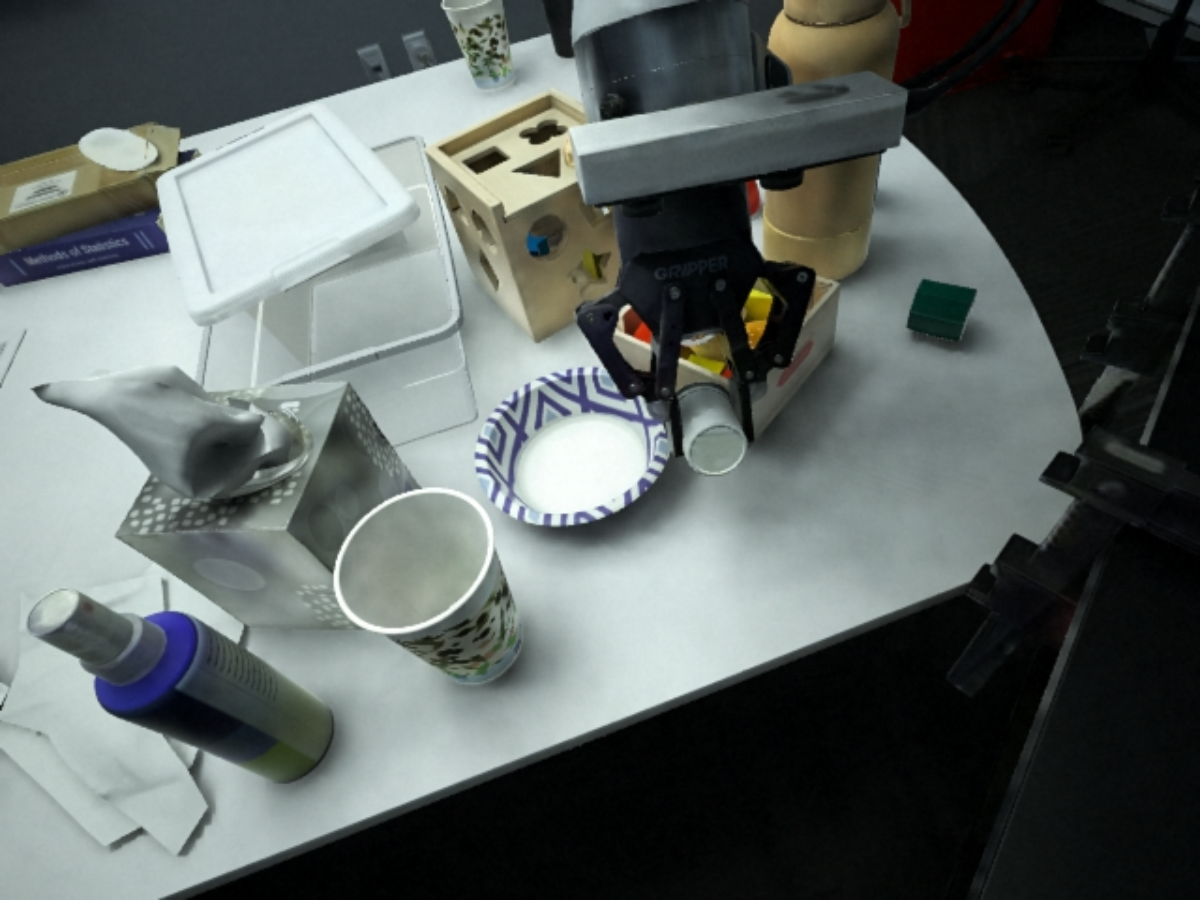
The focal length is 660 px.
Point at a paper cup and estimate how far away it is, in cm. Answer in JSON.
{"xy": [441, 591], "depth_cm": 43.9}
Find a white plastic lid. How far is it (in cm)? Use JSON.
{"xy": [323, 180], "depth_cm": 62.6}
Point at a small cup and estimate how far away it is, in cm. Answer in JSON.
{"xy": [707, 432], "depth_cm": 39.1}
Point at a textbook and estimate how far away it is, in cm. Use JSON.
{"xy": [45, 255], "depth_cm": 83.7}
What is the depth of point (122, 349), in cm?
73.0
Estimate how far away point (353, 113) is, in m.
1.026
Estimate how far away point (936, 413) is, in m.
0.492
